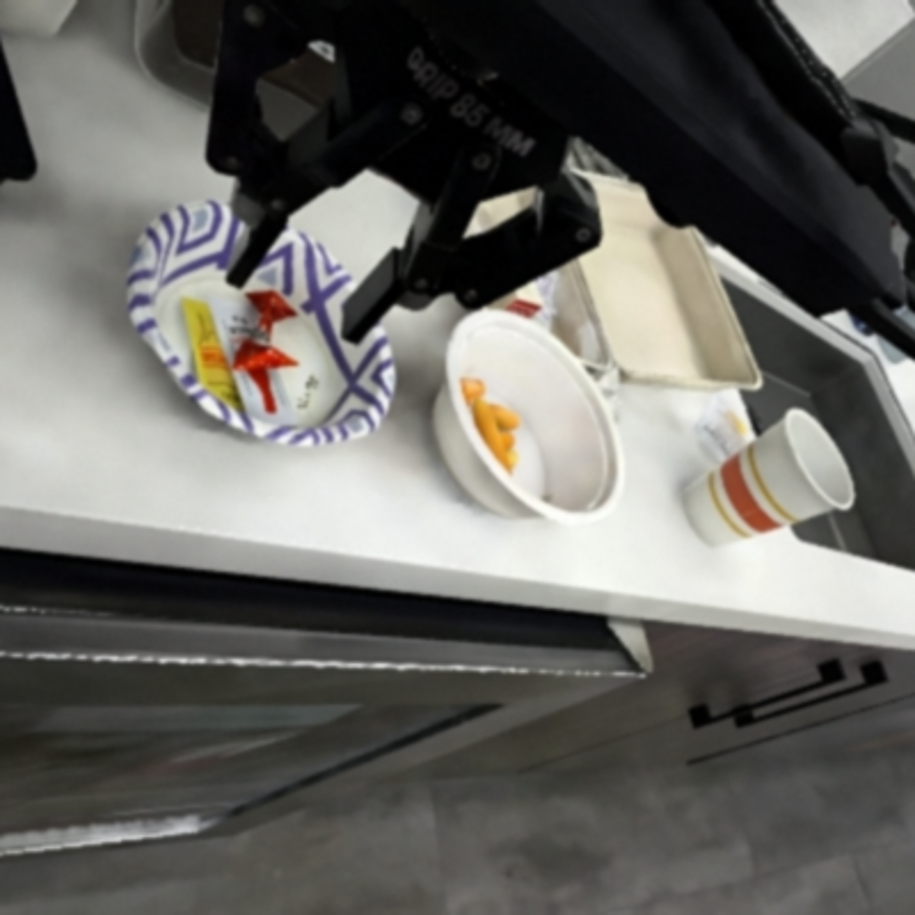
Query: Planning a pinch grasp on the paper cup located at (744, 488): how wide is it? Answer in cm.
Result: 7.2
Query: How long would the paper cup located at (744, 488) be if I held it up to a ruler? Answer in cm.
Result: 13.5
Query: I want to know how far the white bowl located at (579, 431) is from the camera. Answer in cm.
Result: 58.1
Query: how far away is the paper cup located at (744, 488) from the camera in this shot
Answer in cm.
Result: 65.6
